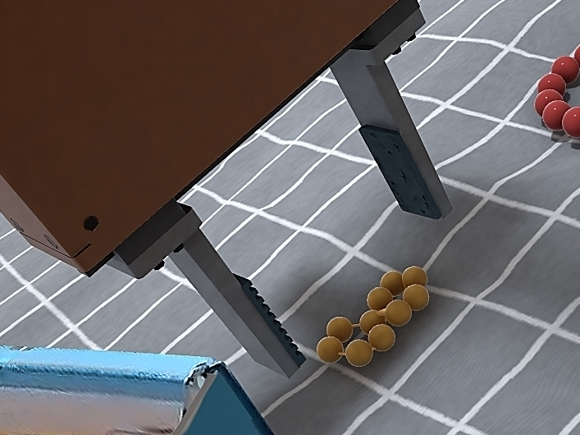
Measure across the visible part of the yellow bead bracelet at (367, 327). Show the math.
Physical span ≈ 5.2 cm
Opposite edges: (327, 362), (427, 277)
Span in the image = √((427 - 327)² + (362 - 277)²) = 131 px
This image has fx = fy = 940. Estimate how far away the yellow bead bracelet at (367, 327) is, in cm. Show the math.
Distance = focal length · physical span / span in the image = 940 · 5.2 / 131 = 37.3 cm
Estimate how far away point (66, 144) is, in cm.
25.2
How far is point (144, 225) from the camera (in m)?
0.275
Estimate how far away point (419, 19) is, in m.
0.326
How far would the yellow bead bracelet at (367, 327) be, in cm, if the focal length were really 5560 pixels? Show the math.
Distance = focal length · physical span / span in the image = 5560 · 5.2 / 131 = 220.7 cm
